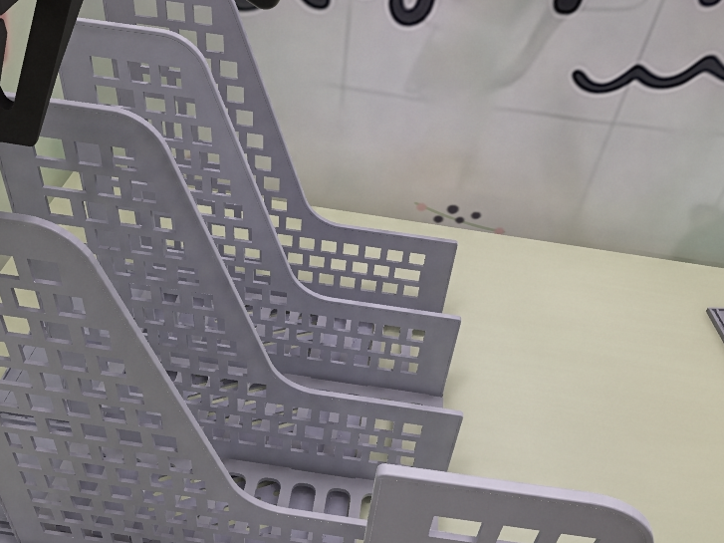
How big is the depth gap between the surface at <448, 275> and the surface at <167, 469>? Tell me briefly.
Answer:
The surface at <448, 275> sits 20.8 centimetres further back.
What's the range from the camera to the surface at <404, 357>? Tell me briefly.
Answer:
It's about 53.4 centimetres away.
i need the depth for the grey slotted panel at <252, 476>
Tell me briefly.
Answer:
Close to 49.6 centimetres.
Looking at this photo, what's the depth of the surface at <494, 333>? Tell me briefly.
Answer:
Roughly 62.9 centimetres from the viewpoint.
